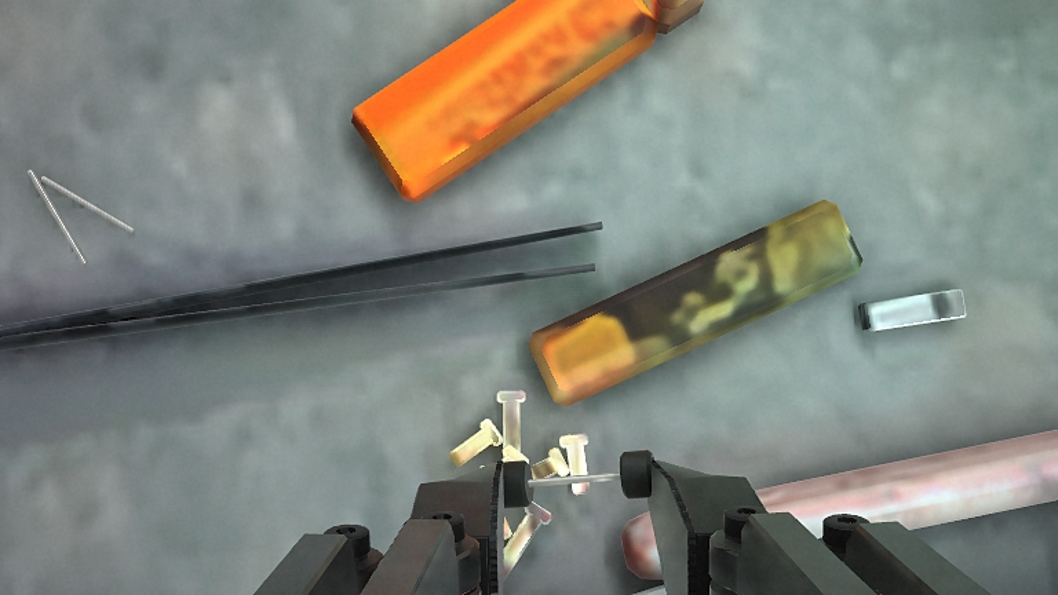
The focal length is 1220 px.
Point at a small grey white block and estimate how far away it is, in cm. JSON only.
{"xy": [904, 310], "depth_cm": 27.1}
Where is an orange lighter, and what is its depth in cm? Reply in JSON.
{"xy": [470, 84], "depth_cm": 26.9}
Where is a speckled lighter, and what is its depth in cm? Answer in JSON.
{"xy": [831, 255], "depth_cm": 26.7}
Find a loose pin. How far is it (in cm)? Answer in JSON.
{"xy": [32, 174], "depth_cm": 27.5}
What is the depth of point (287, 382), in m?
0.277
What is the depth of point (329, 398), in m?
0.277
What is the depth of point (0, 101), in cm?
28.0
